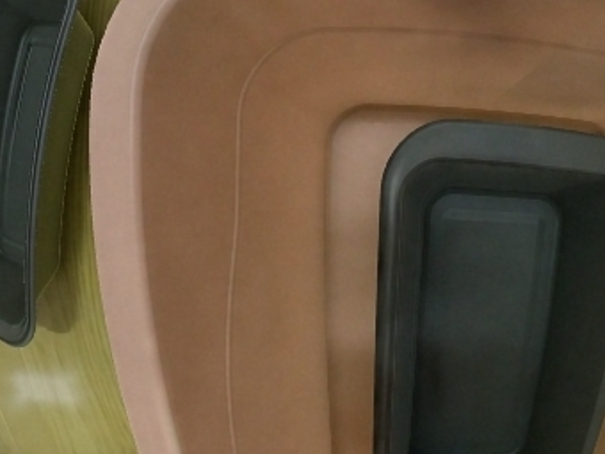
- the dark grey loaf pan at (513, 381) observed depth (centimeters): 24
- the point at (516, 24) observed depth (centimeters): 10
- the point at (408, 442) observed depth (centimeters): 26
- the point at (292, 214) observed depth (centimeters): 19
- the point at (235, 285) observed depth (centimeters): 13
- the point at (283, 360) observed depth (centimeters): 18
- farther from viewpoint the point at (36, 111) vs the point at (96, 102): point at (36, 111)
